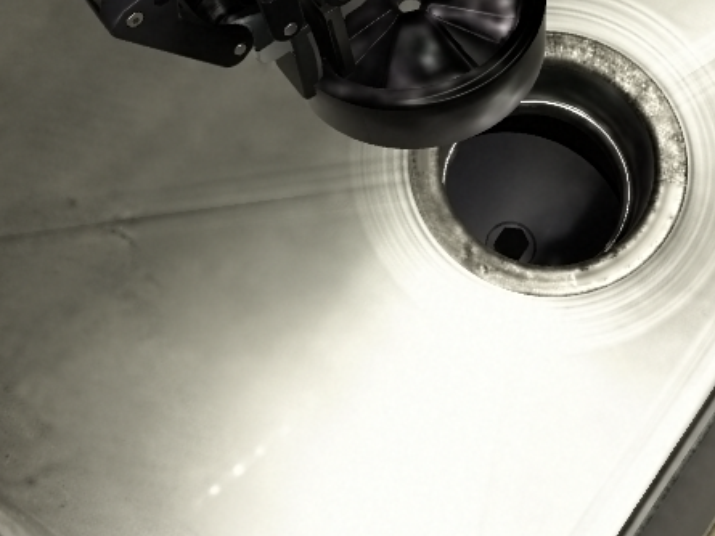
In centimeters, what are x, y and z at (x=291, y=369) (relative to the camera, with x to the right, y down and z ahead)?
(-2.6, 4.0, 77.9)

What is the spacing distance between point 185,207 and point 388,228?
8.2cm

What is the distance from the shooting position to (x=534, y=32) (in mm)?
656

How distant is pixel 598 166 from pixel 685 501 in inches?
10.66

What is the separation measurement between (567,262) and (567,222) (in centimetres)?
2.0

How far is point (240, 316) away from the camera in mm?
783

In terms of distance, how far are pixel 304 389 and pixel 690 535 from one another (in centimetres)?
18.0

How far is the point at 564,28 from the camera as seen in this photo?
0.82 meters

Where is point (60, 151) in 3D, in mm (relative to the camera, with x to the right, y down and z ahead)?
(-120, -47, 797)

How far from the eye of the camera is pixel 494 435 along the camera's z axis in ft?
2.55

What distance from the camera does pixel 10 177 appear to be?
793 mm

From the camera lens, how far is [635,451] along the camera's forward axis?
773 millimetres

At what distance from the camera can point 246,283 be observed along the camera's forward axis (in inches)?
31.01

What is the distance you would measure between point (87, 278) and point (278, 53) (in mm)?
186

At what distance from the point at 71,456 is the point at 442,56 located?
0.740 ft

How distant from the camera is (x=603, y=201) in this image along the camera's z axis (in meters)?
0.94

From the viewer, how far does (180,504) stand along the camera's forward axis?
760 mm

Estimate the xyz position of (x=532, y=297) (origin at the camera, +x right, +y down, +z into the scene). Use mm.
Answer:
(70, 12, 794)
